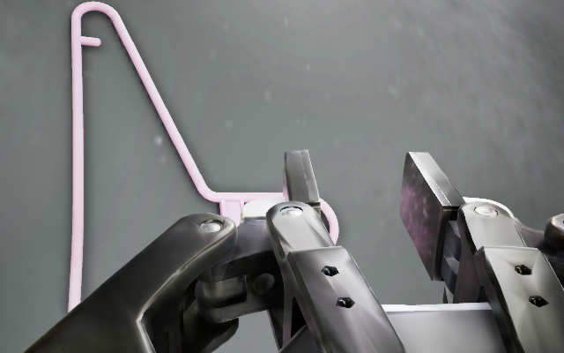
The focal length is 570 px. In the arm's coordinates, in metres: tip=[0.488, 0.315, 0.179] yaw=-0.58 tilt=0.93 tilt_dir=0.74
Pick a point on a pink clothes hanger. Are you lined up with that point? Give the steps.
Pink clothes hanger: at (227, 202)
Going straight down, the gripper lands at: (188, 330)
Offset right in the image ~ 0.026 m
Offset up in the image ~ 0.096 m
Image right, in the arm's axes = (cos(yaw), sin(yaw)) = (cos(-0.58), sin(-0.58)) = (0.836, -0.548)
Image up, in the arm's axes = (-sin(yaw), cos(yaw)) = (0.548, 0.836)
Move = offset right * image right + offset up * image up = 0.026 * (0.836, -0.548) + 0.096 * (0.548, 0.836) = (0.074, 0.066) m
Goal = tip + move = (0.488, 0.315) + (0.074, 0.066) = (0.562, 0.381) m
Distance to move = sqrt(0.074**2 + 0.066**2) = 0.099 m
Lined up (within 0.02 m)? 0.099 >= 0.02, so no
